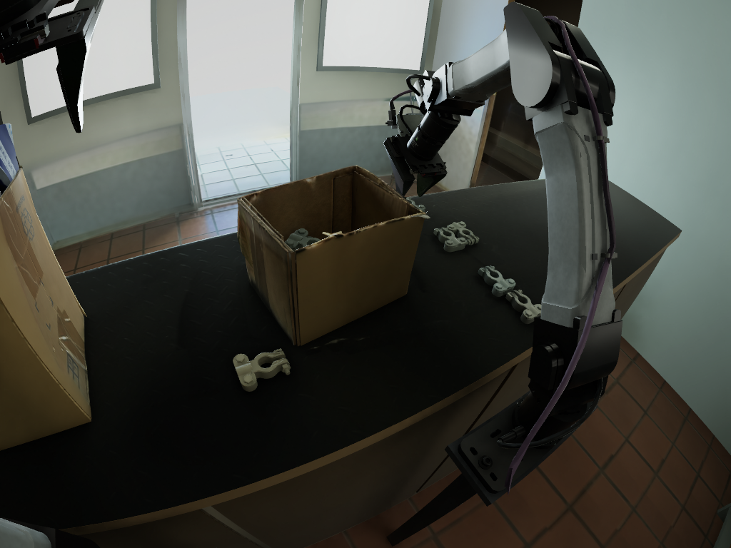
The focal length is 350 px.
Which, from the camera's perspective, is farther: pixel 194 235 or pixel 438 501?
pixel 194 235

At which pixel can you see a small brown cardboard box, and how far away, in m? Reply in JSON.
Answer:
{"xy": [323, 282], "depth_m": 0.386}

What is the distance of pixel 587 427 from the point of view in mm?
1358

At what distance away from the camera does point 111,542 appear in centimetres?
28.4

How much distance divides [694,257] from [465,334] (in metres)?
1.893

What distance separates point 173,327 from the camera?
418 millimetres

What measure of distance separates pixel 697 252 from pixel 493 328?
1841 mm

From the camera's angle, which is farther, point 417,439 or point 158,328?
point 417,439

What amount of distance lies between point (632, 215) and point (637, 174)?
39.40 inches

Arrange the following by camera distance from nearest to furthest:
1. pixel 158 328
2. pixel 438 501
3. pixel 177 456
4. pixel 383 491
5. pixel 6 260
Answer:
1. pixel 6 260
2. pixel 177 456
3. pixel 158 328
4. pixel 438 501
5. pixel 383 491

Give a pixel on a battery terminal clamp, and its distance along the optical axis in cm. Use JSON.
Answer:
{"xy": [249, 368], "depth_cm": 36.9}

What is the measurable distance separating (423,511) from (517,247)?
60.5cm

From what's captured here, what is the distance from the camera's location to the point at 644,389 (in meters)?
1.525

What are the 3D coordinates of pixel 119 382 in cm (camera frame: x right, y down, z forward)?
(-30.1, 13.2, 33.9)

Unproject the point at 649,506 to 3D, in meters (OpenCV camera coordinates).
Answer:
(1.338, 1.099, 0.989)

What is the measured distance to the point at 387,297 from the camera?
485 millimetres

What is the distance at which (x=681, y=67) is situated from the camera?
3.465ft

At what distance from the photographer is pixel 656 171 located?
1419 mm

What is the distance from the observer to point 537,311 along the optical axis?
487 mm
